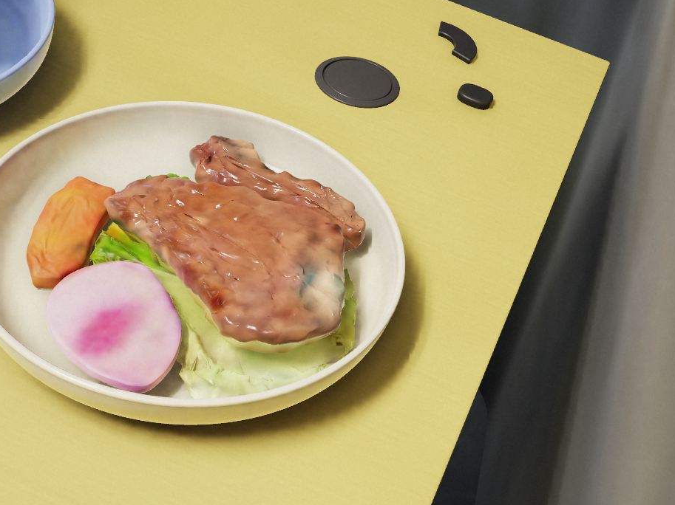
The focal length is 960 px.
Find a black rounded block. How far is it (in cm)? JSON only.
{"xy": [480, 94], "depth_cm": 65.9}
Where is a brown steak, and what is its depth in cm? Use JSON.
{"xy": [225, 231], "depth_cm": 46.8}
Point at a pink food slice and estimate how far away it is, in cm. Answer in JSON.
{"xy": [132, 350], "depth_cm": 42.5}
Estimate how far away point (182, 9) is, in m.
0.666
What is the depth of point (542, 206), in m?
0.595
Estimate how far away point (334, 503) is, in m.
0.416
